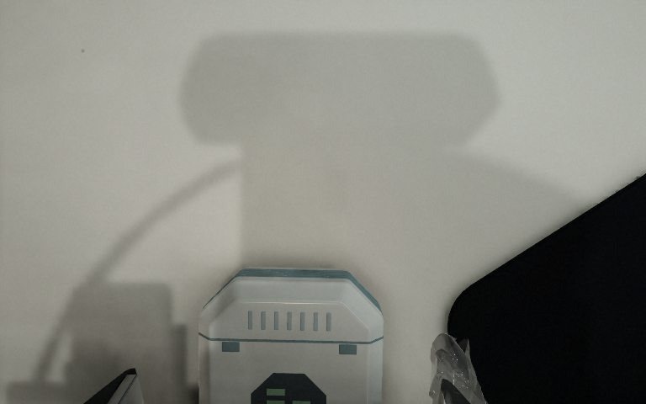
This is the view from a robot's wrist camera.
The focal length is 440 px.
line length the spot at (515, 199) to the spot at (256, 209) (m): 0.071
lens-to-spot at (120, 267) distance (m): 0.122
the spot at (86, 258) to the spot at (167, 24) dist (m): 0.068
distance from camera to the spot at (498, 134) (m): 0.117
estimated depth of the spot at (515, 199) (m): 0.118
